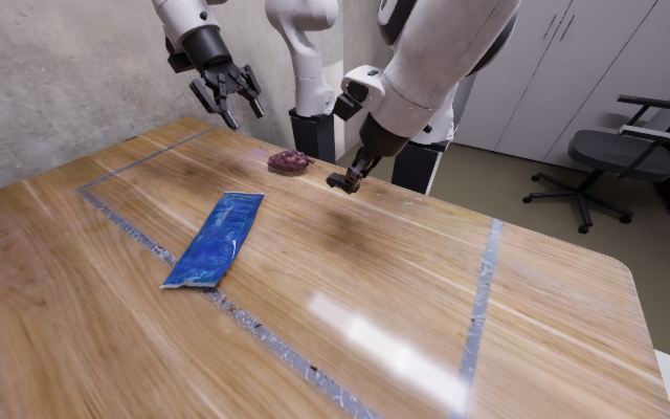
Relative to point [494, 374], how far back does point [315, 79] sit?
0.551 m
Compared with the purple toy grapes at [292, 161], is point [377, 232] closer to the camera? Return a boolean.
true
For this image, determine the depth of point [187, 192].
0.625 m
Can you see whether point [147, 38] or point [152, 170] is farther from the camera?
point [147, 38]
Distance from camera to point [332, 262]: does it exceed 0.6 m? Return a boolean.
false
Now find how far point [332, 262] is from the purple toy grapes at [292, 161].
0.324 m
